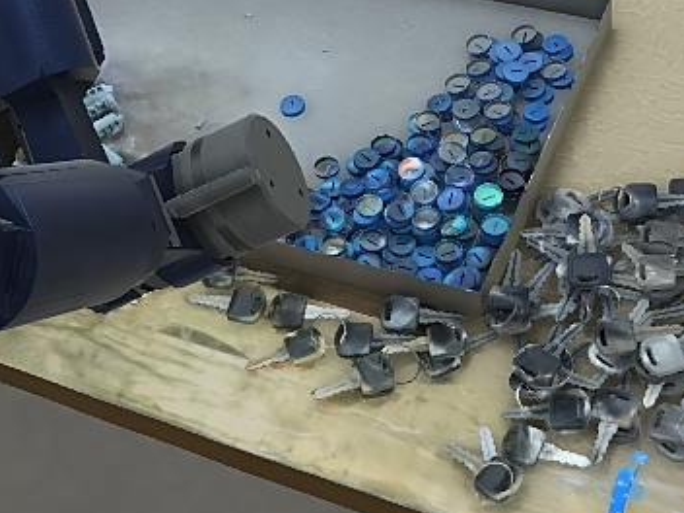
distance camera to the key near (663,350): 3.7 ft
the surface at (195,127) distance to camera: 4.3 ft
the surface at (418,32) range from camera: 4.4 ft
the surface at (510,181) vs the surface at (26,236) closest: the surface at (26,236)
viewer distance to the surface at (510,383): 3.8 ft
